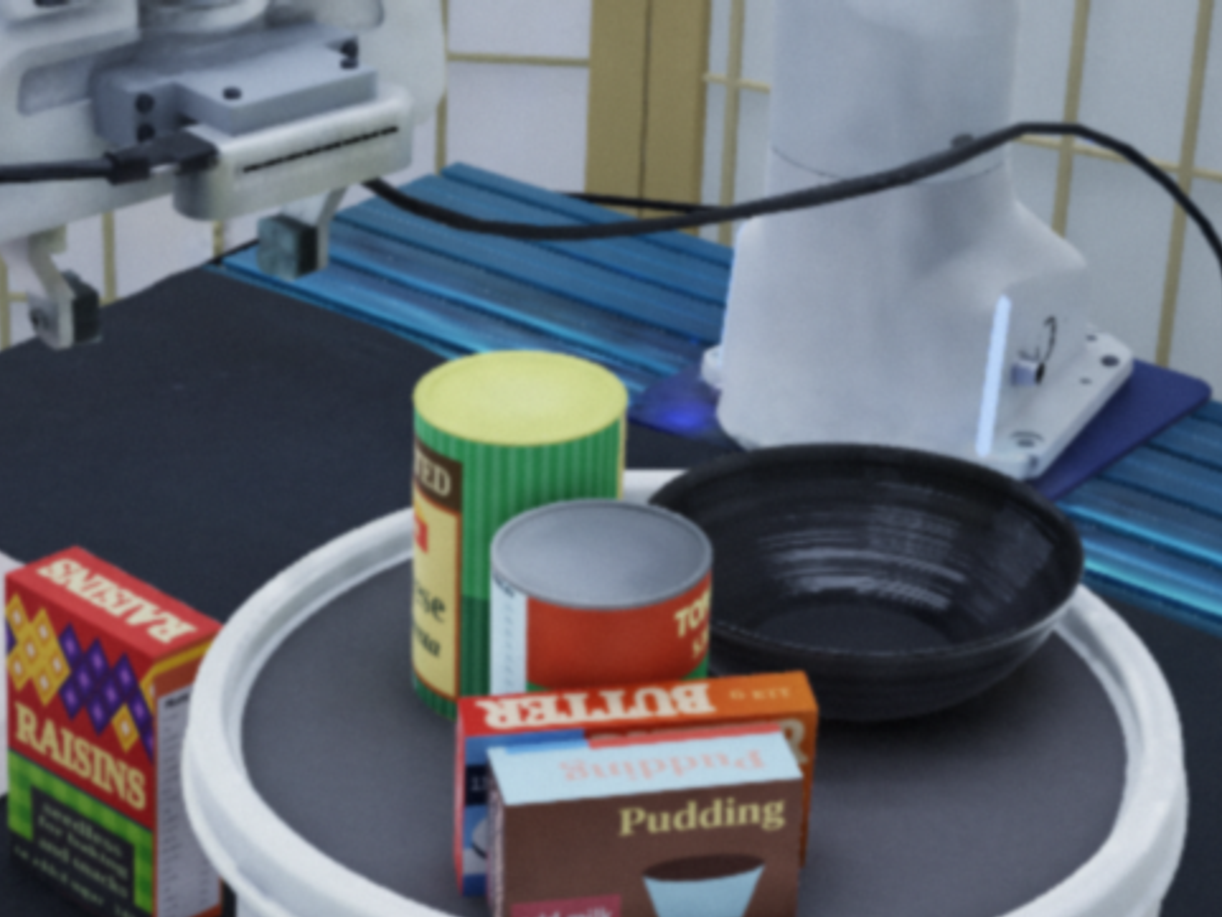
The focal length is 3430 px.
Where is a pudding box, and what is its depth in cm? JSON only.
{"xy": [613, 849], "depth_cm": 93.6}
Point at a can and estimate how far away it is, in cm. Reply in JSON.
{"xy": [649, 613], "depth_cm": 96.3}
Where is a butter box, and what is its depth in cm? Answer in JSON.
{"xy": [664, 699], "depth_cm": 96.5}
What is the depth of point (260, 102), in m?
1.036
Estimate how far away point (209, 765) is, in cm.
101.7
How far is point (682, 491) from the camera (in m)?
1.109
